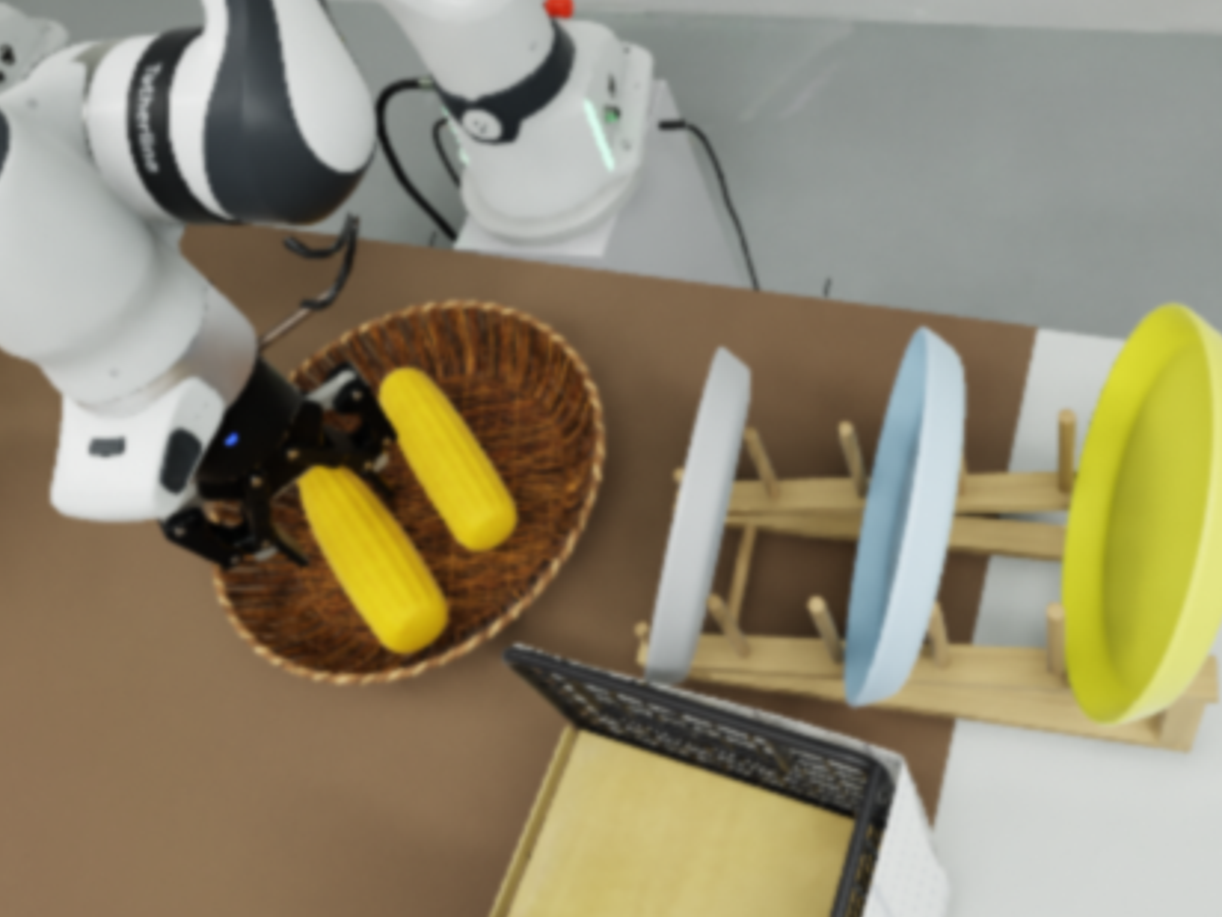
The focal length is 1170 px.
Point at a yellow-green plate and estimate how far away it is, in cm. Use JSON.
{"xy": [1170, 532], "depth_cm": 51.2}
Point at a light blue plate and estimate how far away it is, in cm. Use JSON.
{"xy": [900, 497], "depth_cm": 66.1}
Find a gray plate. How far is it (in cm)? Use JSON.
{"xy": [713, 425], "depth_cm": 57.0}
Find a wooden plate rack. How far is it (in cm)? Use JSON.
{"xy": [802, 511], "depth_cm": 70.1}
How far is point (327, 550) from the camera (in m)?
0.750
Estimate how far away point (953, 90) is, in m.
1.941
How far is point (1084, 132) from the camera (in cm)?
182.5
